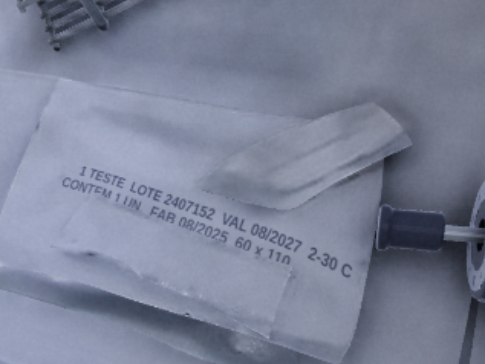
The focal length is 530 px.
What's the overall length of the torn strip at pixel (x=282, y=179) (centimeters)?

4.7

Guess how far the white pouch at pixel (x=65, y=167) is from the lens. [centimeters]

15.8

